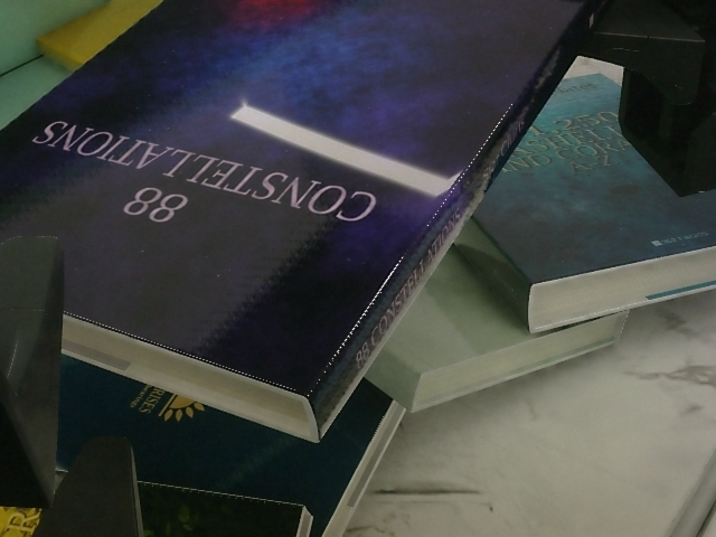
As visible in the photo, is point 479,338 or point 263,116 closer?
point 263,116

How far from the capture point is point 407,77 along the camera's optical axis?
1.000ft

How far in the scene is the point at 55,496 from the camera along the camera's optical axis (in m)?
0.233

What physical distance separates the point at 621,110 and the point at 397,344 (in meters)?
0.150

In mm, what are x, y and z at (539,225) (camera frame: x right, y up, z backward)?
(85, 20, -456)

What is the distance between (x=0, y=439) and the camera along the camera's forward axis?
0.444 feet

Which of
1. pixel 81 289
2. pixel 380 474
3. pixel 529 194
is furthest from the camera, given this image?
pixel 529 194

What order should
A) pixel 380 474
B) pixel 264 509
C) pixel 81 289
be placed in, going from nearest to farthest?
pixel 81 289 < pixel 264 509 < pixel 380 474

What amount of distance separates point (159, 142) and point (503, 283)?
19.7cm

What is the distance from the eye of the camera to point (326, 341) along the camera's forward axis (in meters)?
0.224

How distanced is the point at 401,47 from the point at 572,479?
0.212 meters

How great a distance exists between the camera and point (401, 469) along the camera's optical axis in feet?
1.450

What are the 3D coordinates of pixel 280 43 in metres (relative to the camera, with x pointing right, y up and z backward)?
(-0.026, 0.077, -0.331)

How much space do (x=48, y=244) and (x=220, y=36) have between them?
161mm

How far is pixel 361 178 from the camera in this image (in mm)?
269

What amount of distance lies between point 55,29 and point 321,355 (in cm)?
59.0

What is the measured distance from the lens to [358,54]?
1.048ft

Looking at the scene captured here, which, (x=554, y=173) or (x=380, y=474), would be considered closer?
(x=380, y=474)

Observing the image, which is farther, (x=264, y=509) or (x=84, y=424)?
(x=84, y=424)

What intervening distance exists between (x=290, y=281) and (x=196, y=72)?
11.4 centimetres

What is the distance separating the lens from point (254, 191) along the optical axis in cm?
27.1

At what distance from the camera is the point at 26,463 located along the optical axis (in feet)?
0.454

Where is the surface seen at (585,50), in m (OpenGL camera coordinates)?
(0.083, 0.080, -0.358)
